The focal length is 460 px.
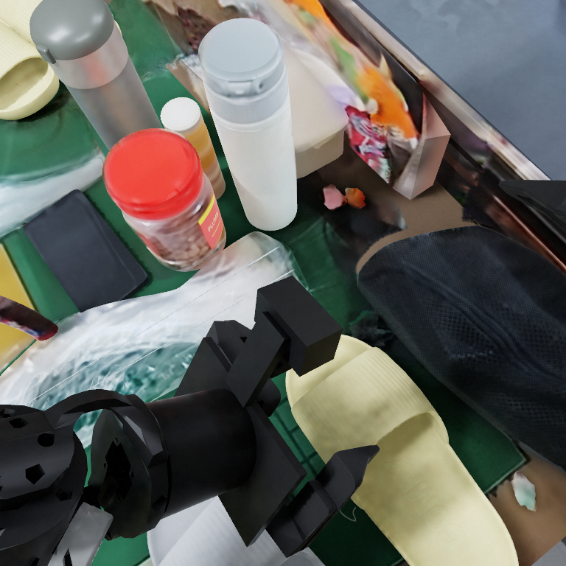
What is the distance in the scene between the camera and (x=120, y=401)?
0.663 feet

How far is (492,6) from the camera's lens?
1.564 ft

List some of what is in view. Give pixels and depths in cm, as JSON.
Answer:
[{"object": "clear jar", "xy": [176, 245], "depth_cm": 45.0}, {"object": "black phone", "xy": [98, 265], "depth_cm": 50.7}, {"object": "snack bag", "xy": [346, 47], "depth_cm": 42.5}, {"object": "grey bottle", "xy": [133, 111], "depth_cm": 44.7}, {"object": "black mesh bag", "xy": [516, 325], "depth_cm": 38.6}]

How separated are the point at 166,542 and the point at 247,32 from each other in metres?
0.415

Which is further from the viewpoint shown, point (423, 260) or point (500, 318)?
point (423, 260)

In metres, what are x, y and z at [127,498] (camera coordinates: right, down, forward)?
(-0.074, 0.102, 0.215)

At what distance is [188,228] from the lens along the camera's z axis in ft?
1.427

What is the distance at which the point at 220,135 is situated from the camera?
0.380 metres

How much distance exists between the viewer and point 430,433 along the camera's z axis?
402 mm

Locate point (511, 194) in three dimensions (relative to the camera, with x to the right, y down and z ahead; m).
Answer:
(0.163, -0.063, 0.325)

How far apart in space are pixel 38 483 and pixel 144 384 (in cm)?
29.9

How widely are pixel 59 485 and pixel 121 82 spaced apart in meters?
0.360

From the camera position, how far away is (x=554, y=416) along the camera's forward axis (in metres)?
0.380

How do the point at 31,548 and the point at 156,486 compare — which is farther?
the point at 156,486

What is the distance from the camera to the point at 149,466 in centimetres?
20.0

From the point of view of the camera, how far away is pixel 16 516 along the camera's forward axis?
160 mm

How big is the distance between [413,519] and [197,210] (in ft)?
1.087

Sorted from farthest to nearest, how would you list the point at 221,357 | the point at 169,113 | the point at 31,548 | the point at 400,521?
1. the point at 169,113
2. the point at 400,521
3. the point at 221,357
4. the point at 31,548
